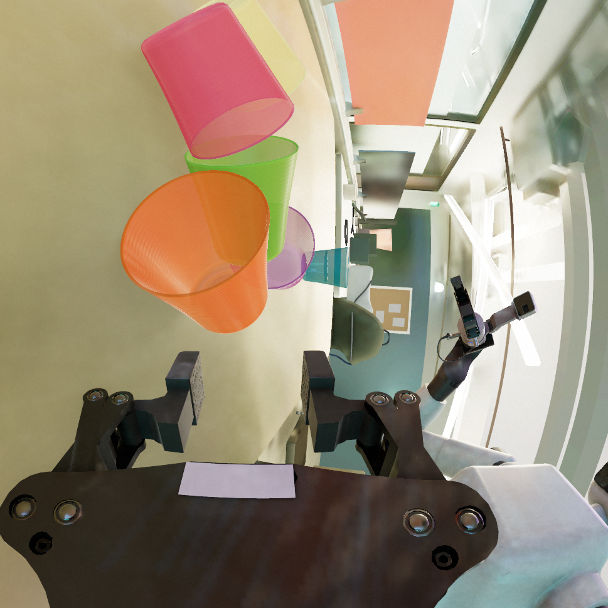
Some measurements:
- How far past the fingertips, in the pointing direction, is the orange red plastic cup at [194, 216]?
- 4.0 inches.
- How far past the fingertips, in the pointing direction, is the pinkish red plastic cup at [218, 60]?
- 2.9 inches.
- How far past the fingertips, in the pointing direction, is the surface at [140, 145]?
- 3.3 inches.
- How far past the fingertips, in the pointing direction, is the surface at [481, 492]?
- 5.0 inches.
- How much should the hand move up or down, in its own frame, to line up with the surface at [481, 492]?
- Down: 11.6 inches.
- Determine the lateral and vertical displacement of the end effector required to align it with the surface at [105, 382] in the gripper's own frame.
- Left: 2.9 inches, then down: 1.0 inches.
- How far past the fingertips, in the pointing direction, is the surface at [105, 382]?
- 1.2 inches.
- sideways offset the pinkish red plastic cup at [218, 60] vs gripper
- Left: 0.8 inches.
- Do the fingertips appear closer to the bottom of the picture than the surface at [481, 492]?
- No.
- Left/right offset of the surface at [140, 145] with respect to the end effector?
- Left: 2.5 inches.
